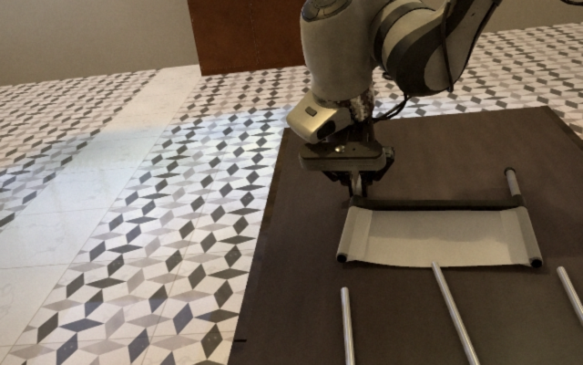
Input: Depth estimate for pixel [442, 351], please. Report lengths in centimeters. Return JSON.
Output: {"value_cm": 61.7}
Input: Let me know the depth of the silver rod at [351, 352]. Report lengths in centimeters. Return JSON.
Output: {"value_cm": 62.0}
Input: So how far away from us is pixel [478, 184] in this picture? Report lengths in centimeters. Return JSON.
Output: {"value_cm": 95.4}
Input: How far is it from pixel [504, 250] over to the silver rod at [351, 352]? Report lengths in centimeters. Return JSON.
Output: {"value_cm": 27.5}
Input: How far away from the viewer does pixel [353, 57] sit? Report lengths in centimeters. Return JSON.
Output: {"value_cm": 72.2}
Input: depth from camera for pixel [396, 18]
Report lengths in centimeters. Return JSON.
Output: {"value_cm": 70.0}
